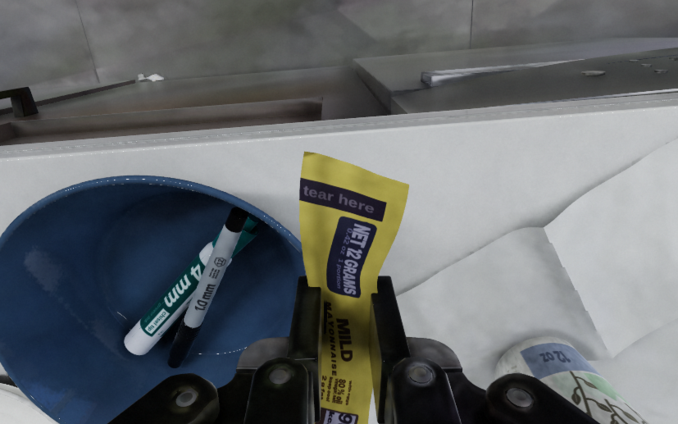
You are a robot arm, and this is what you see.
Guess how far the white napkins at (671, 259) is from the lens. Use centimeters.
The depth is 27 cm.
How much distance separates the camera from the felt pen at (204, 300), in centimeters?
Looks like 23 cm.
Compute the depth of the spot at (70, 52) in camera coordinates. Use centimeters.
About 100 cm from the camera.
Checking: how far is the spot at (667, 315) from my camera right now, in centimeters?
Somewhere near 28 cm.
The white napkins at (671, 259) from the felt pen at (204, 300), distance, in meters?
Looks like 0.29 m.
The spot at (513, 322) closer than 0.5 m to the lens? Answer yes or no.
Yes.
